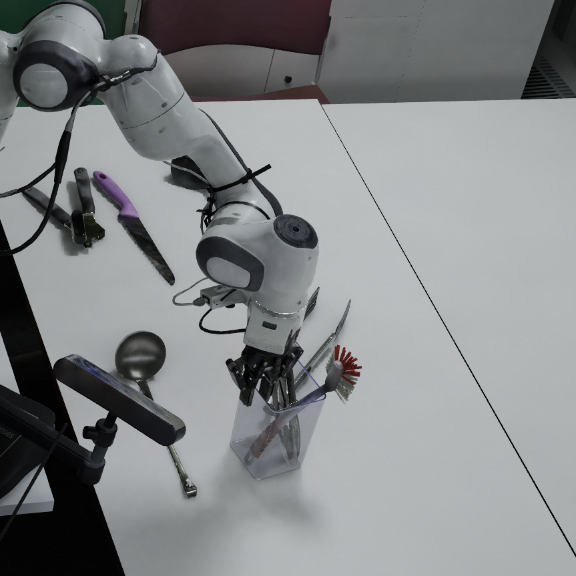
**Give the depth of the surface at (98, 450) relative to the camera. A rough figure will do.**
2.3m

**From where the camera stands, is the surface at (451, 189) or the silver metal ladle seen at (133, 359) closer?**
the silver metal ladle seen at (133, 359)

**Tell me if the dark handled utensil seen at (74, 222) is beyond 6m from the camera.**
no

